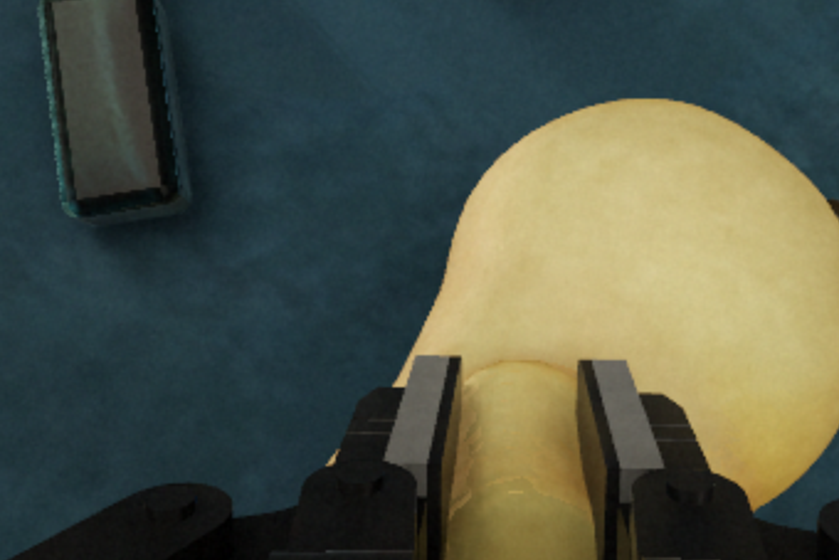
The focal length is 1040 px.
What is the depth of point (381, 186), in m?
0.367
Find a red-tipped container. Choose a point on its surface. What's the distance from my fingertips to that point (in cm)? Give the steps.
Where the fingertips would meet: at (518, 440), depth ≈ 14.7 cm
Red-tipped container: at (95, 124), depth ≈ 32.1 cm
Forward = object depth - fingertip depth = 32.1 - 14.7 = 17.4 cm
Right of the fingertips ≈ -12.6 cm
Down from the fingertips ≈ -4.8 cm
Straight-line distance = √(forward² + right² + down²) = √(17.4² + (-12.6)² + (-4.8)²) = 22.0 cm
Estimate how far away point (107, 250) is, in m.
0.350
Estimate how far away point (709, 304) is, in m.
0.182
